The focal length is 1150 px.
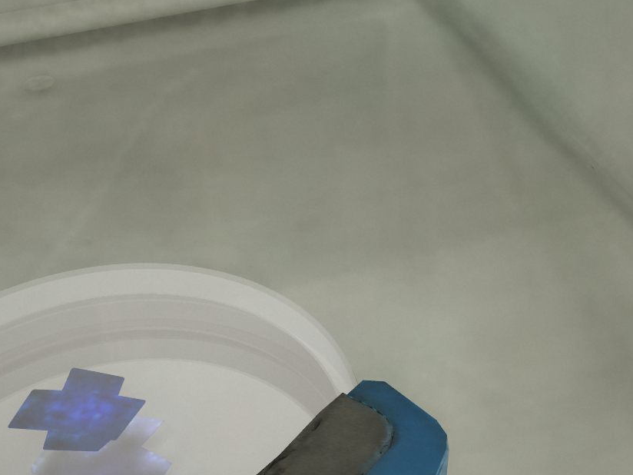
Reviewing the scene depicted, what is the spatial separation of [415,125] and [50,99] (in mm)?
109

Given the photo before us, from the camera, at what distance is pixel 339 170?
30.8 cm

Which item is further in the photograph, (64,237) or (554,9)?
(554,9)

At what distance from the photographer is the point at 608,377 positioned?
23.8 centimetres

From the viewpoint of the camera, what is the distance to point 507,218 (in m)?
0.287

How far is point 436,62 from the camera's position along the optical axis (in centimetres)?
35.4

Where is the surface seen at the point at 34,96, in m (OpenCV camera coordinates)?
(-0.084, -0.042, 0.347)

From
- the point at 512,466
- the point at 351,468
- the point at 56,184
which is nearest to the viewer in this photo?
the point at 351,468

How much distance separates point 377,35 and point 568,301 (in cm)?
14.1

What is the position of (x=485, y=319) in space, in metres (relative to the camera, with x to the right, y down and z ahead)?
(0.038, 0.018, 0.255)

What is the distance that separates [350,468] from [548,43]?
0.195 metres

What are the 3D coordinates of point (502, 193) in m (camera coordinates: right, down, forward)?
(0.048, -0.011, 0.296)

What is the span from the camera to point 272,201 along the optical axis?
29.7cm

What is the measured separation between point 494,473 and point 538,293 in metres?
0.057

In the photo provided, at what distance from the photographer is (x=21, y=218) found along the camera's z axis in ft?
0.971

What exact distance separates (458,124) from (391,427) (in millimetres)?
170

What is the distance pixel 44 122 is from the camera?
33.4 cm

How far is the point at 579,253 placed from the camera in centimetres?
27.4

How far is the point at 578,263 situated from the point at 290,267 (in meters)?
0.068

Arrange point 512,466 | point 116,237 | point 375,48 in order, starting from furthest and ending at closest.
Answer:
point 375,48 → point 116,237 → point 512,466

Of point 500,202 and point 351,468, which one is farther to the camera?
point 500,202

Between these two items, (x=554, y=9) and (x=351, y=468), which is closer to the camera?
(x=351, y=468)

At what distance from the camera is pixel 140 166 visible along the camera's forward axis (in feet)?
1.030
